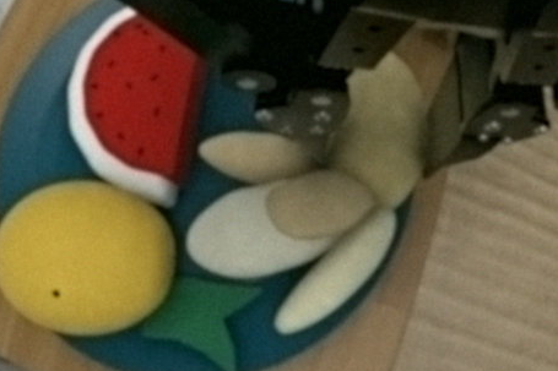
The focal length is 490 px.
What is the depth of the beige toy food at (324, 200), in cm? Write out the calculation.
True size ≈ 10.1 cm
Edges: (197, 262), (426, 152)
Apparent size = √((426 − 197)² + (262 − 152)²) = 254 px
Distance from the camera = focal length × true size / apparent size = 490 × 10.1 / 254 = 19.5 cm
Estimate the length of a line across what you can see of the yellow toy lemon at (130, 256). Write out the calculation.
True size ≈ 6.5 cm
Edges: (111, 331), (145, 200)
Apparent size = √((145 − 111)² + (331 − 200)²) = 135 px
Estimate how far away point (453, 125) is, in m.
0.146
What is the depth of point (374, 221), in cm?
18.5
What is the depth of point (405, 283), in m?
0.260
